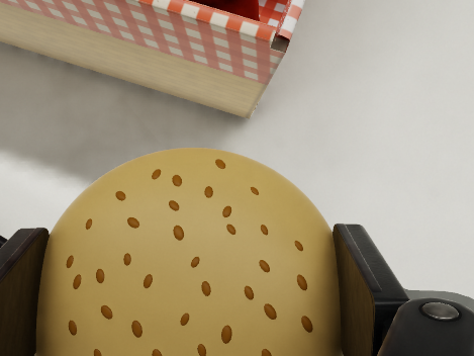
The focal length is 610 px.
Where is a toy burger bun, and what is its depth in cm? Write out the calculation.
Location: (151, 288)
Edges: (37, 309), (339, 293)
Apparent size = √((339 - 37)² + (309 - 293)²) = 302 px
Actual size ≈ 6.0 cm
Depth = focal length × actual size / apparent size = 610 × 6.0 / 302 = 12.1 cm
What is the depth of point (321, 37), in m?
0.32
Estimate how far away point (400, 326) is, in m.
0.08
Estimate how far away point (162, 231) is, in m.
0.12
